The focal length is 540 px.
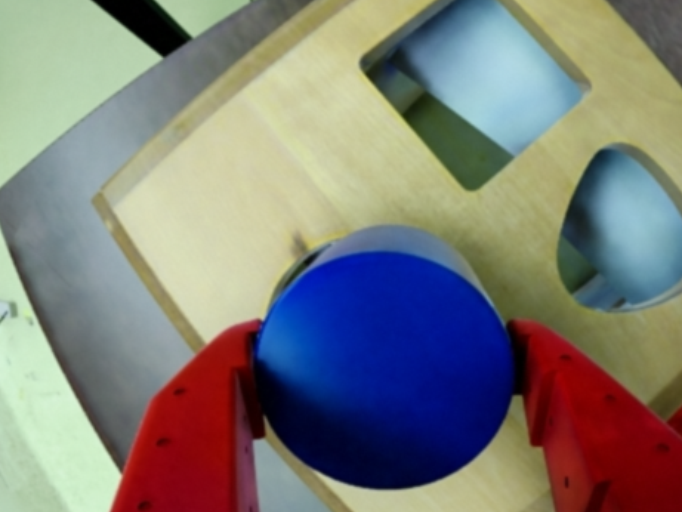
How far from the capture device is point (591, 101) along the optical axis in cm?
11.5

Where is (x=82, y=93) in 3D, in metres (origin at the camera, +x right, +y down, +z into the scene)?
(-0.588, -0.342, 1.089)

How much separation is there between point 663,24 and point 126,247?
0.925ft

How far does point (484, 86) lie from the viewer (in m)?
0.140

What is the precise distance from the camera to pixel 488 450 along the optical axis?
11.9 centimetres

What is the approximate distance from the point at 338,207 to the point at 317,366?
56 millimetres

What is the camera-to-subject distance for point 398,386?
7.3cm

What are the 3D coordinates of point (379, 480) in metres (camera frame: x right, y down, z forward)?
(0.005, 0.033, 0.076)

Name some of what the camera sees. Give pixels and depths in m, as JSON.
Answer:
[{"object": "blue cylinder", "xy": [354, 370], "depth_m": 0.074}]

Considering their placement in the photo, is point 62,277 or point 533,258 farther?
point 62,277

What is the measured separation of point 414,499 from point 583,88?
4.31 inches

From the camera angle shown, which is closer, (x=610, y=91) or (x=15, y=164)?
(x=610, y=91)

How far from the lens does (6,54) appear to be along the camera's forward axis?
1126 millimetres

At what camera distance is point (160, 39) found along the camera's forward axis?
31.08 inches

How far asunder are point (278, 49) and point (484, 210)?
0.063 m

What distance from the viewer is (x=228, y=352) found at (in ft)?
0.249

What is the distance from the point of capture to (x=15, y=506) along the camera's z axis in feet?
3.706

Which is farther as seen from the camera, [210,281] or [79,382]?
[79,382]
